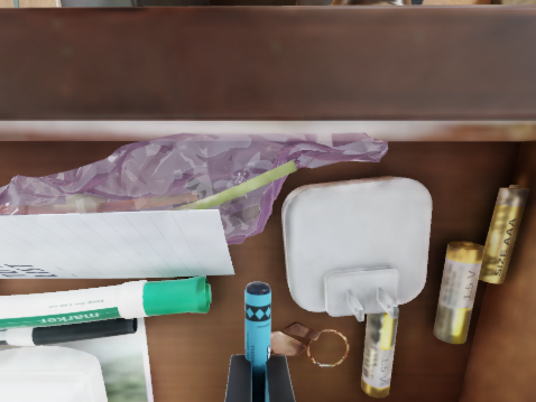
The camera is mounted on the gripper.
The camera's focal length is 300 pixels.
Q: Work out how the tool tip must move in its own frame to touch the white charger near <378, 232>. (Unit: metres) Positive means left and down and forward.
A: -0.051, -0.046, 0.032
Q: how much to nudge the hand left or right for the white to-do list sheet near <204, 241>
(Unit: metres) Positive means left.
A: 0.019
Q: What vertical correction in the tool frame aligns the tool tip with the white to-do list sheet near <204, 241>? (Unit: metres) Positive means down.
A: -0.046
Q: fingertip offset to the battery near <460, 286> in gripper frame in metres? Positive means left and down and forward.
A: -0.095, -0.020, 0.040
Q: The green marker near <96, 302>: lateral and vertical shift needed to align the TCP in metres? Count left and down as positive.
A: 0.072, -0.013
